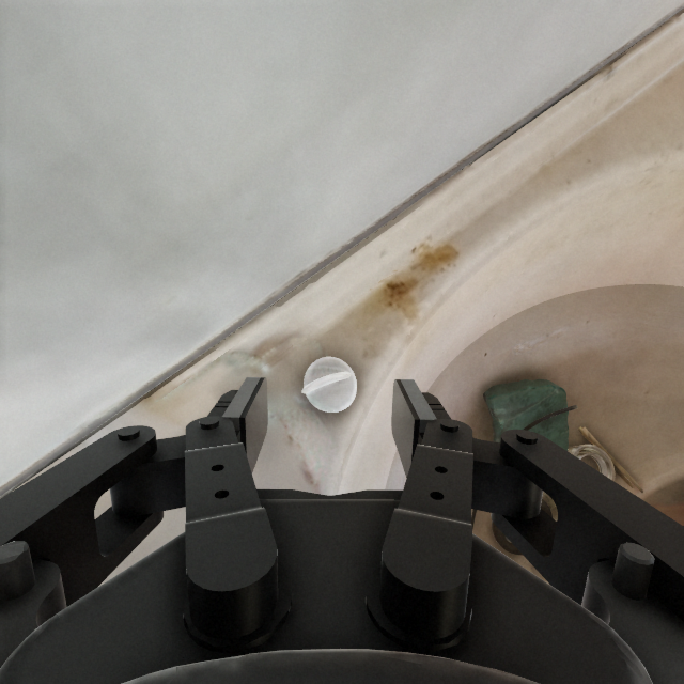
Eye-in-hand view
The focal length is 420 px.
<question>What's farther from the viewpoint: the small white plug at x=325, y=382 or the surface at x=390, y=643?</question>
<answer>The small white plug at x=325, y=382</answer>
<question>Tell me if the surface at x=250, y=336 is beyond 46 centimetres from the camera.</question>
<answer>No</answer>
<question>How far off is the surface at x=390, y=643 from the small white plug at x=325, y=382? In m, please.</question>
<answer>0.129 metres</answer>
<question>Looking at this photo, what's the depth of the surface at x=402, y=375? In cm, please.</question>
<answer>26.2 centimetres</answer>
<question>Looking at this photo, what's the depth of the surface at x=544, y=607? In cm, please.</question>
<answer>6.0 centimetres</answer>
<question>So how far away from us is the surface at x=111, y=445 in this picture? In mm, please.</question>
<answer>100 millimetres</answer>
